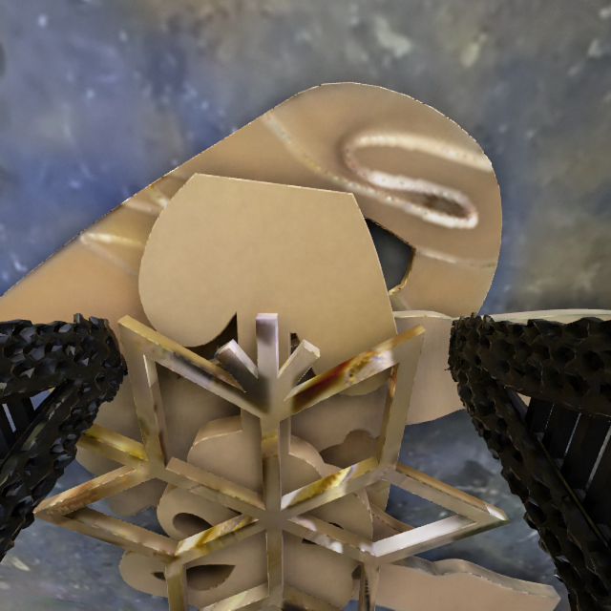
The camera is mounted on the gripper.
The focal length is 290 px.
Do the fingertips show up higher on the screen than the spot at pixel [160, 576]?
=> yes
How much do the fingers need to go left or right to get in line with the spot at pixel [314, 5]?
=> right by 0.7 cm
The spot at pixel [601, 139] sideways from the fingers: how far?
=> right by 9.2 cm
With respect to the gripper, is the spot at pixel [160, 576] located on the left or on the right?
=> left
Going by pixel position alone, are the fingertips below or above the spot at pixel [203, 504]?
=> above
